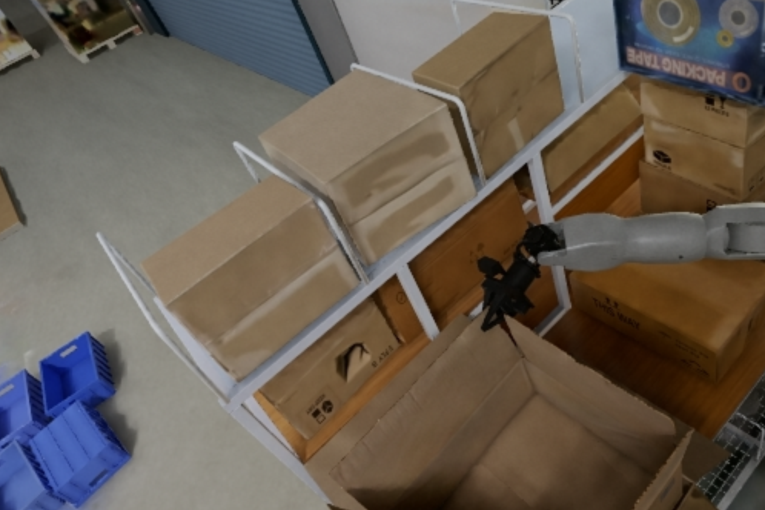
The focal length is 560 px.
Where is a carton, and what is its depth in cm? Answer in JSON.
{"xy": [228, 301], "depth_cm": 98.6}
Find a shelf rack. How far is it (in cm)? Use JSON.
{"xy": [592, 80], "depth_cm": 147.9}
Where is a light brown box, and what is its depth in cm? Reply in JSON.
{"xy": [673, 148], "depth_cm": 154.1}
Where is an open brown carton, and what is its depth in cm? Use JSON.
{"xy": [539, 449], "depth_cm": 125.6}
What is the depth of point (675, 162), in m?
1.57
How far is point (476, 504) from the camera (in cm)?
121.8
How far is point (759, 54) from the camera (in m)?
1.13
